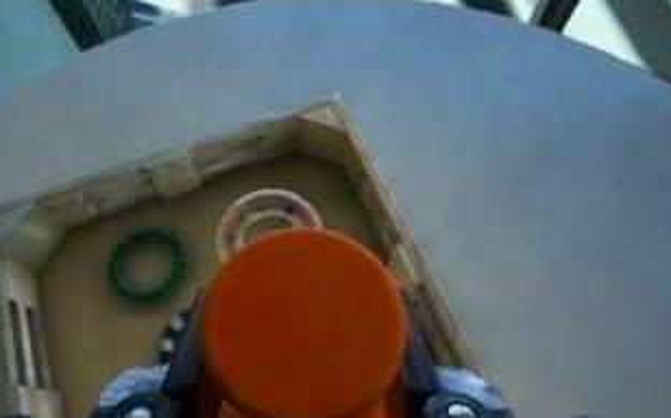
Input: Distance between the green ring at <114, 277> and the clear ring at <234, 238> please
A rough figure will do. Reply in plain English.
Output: Straight-line distance, the green ring at <114, 277> to the clear ring at <234, 238>: 10 cm.
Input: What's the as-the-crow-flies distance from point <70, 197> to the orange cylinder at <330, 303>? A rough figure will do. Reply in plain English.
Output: In the real scene, point <70, 197> and the orange cylinder at <330, 303> are separated by 32 cm, point to point.
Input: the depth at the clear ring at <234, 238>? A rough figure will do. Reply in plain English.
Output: In this image, the depth of the clear ring at <234, 238> is roughly 35 cm.
